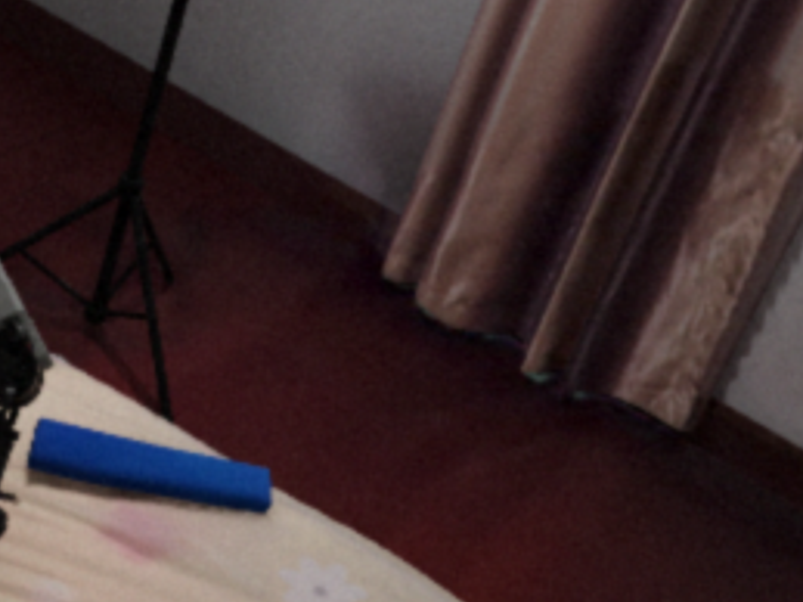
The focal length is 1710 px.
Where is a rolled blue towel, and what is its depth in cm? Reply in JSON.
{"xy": [91, 445], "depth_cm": 200.3}
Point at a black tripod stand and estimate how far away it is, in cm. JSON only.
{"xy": [134, 203], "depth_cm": 294.2}
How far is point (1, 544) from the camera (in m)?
1.880
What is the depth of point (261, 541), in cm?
200.5
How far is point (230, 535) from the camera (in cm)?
199.8
